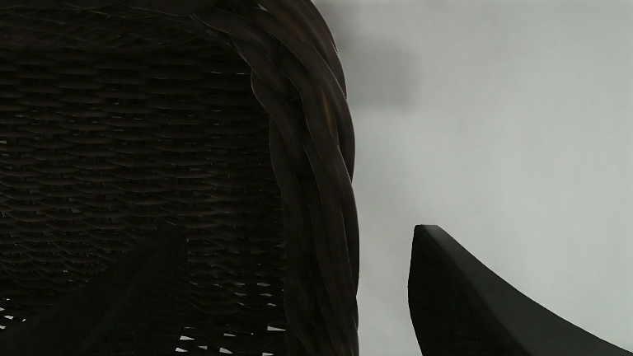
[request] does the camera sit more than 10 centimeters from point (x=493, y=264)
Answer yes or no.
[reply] Yes.
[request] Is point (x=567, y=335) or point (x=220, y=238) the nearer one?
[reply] Point (x=567, y=335) is closest.
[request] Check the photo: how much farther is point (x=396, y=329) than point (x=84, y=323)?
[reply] Just about 15.9 centimeters.
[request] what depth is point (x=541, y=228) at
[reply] Close to 20.6 centimeters.
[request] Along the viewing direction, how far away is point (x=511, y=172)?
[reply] I'd estimate 20.1 centimeters.
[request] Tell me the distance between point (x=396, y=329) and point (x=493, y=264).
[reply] Estimated: 5.6 centimeters.
